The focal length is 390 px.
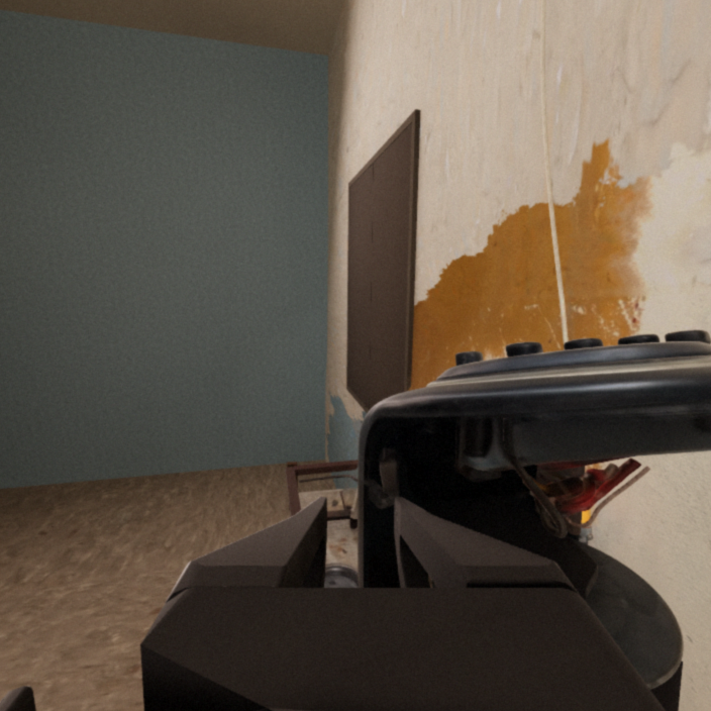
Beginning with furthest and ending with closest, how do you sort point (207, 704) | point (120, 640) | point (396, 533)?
1. point (120, 640)
2. point (396, 533)
3. point (207, 704)

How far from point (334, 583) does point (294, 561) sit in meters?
1.175

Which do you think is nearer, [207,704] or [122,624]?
[207,704]

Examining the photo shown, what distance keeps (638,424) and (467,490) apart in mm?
117

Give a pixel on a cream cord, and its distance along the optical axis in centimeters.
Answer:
(543, 27), 59.4 centimeters

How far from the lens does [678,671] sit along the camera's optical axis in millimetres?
127

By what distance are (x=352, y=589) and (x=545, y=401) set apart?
0.054m

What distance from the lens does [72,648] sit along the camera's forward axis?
1.421 meters

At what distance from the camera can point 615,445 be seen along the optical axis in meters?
0.100

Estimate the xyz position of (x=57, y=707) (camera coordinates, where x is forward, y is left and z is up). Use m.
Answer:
(1.229, 0.926, -1.092)

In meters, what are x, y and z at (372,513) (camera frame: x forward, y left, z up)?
(0.178, -0.007, -0.071)

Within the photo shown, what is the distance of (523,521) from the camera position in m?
0.183

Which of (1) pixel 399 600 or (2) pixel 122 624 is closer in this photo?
(1) pixel 399 600

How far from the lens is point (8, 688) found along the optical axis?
1281mm

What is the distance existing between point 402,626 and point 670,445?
8.3 cm

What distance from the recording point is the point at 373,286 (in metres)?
1.615

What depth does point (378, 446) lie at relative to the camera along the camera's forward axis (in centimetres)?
17.7

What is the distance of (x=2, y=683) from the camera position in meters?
1.296
